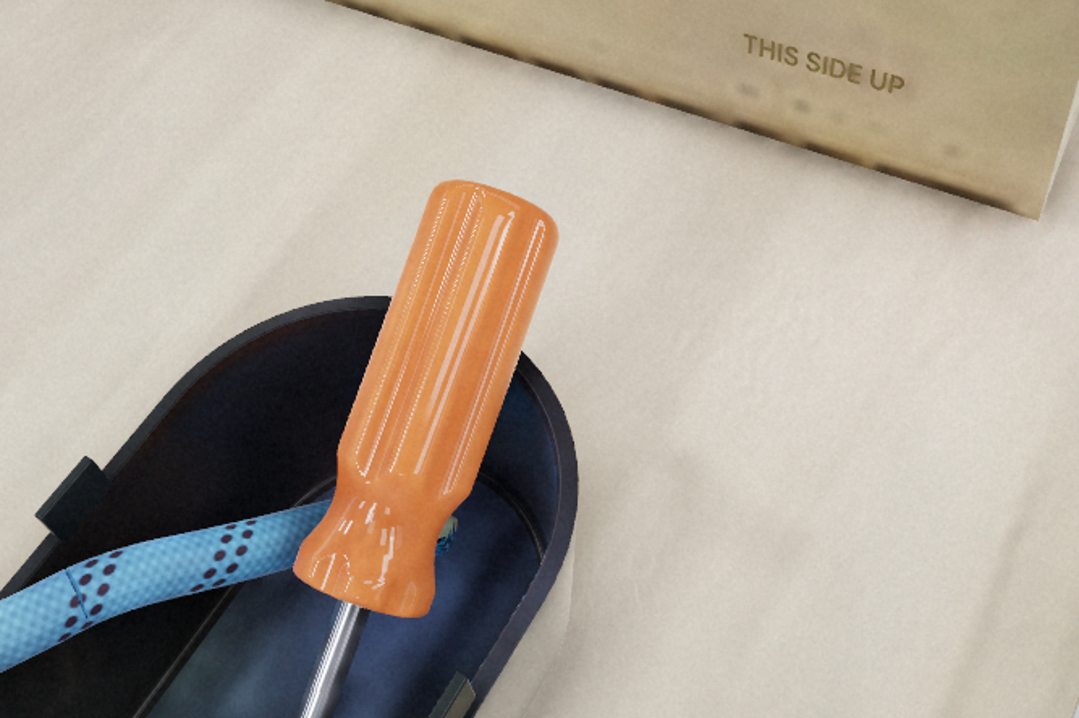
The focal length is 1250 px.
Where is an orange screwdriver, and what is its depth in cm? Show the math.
Position in the image: (448, 314)
Edges: (338, 472), (451, 512)
Apparent span = √((451 − 338)² + (512 − 472)²) = 120 px
Physical span ≈ 2.4 cm
Distance from the camera = focal length × physical span / apparent span = 1250 × 2.4 / 120 = 25.0 cm
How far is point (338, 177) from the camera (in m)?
0.379
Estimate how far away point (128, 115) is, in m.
0.405
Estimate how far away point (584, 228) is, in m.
0.357
